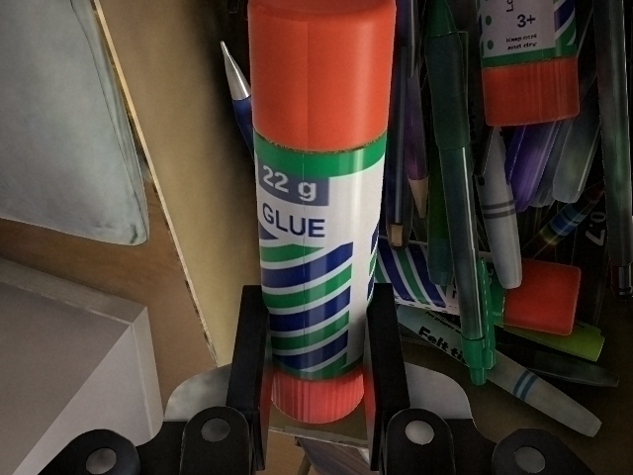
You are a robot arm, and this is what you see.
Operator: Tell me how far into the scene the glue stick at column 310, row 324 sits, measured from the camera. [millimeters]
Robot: 135 mm
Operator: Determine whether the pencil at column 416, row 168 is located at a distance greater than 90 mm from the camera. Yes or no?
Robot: Yes
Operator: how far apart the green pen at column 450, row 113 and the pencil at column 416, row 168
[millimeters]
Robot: 26 mm
